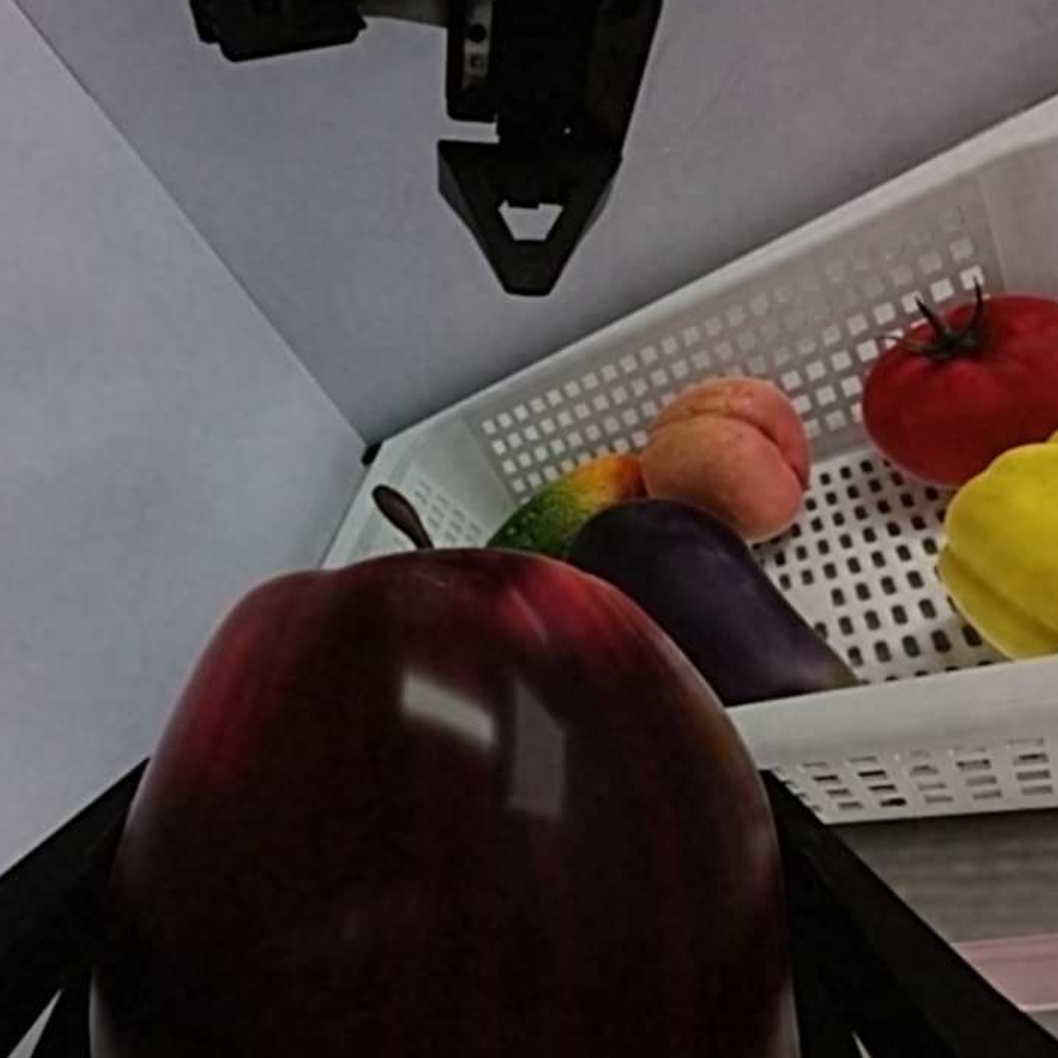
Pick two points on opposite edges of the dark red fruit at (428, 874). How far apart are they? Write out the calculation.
Physical span ≈ 5.8 cm
Opposite edges: (109, 874), (782, 874)
Apparent span = 782 − 109 = 673 px
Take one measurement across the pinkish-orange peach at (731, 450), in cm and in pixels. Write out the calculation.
Physical span ≈ 7.8 cm
Opposite edges: (657, 415), (807, 487)
Apparent span = √((807 − 657)² + (487 − 415)²) = 166 px
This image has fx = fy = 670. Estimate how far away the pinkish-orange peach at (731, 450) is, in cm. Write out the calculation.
Depth = focal length × physical span ÷ apparent span = 670 × 7.8 ÷ 166 = 31.5 cm
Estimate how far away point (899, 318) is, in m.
0.311
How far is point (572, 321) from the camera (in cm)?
72.3
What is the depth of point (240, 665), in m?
0.063
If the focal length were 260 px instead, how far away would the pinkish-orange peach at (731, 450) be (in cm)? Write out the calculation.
Depth = focal length × physical span ÷ apparent span = 260 × 7.8 ÷ 166 = 12.2 cm
